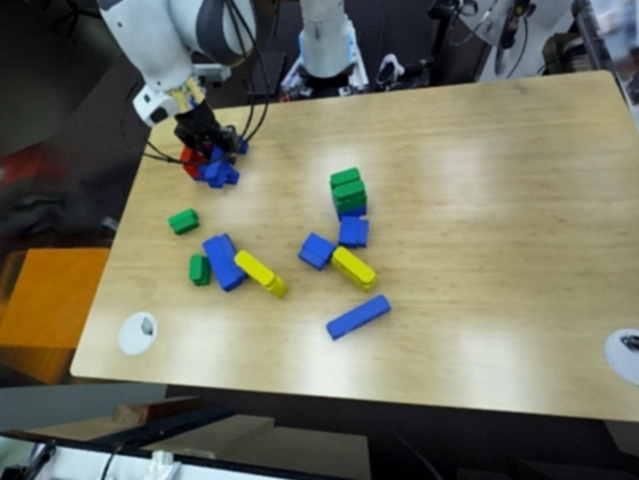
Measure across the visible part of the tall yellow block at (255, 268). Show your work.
Actual span ≈ 12.9 cm
Edges: (237, 254), (285, 293)
Span in pixels = sqrt((285 - 237)^2 + (293 - 254)^2) = 62 px
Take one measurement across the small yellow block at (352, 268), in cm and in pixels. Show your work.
Actual span ≈ 10.4 cm
Edges: (333, 252), (374, 285)
Span in pixels = sqrt((374 - 333)^2 + (285 - 252)^2) = 53 px
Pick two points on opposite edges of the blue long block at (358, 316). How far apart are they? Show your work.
Actual span ≈ 12.5 cm
Edges: (328, 333), (388, 301)
Span in pixels = sqrt((388 - 328)^2 + (333 - 301)^2) = 68 px
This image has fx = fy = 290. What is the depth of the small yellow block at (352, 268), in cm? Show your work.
Depth = focal length * actual span / span in pixels = 290 * 10.4 / 53 = 56.9 cm
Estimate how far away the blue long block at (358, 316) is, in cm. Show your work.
Depth = focal length * actual span / span in pixels = 290 * 12.5 / 68 = 53.3 cm
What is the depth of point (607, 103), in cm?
65.2
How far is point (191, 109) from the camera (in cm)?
53.0
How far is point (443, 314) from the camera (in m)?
0.54
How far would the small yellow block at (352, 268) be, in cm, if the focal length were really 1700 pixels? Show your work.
Depth = focal length * actual span / span in pixels = 1700 * 10.4 / 53 = 333.6 cm
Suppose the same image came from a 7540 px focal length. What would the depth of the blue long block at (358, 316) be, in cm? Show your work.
Depth = focal length * actual span / span in pixels = 7540 * 12.5 / 68 = 1386.0 cm
